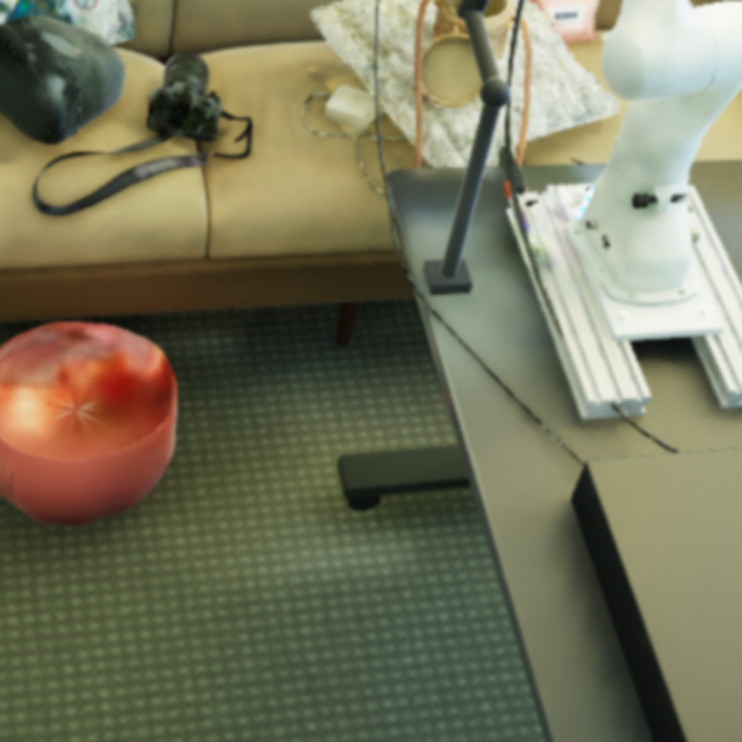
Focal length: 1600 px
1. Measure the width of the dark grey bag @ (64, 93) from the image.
23 cm.
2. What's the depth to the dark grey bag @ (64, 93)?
265 cm.
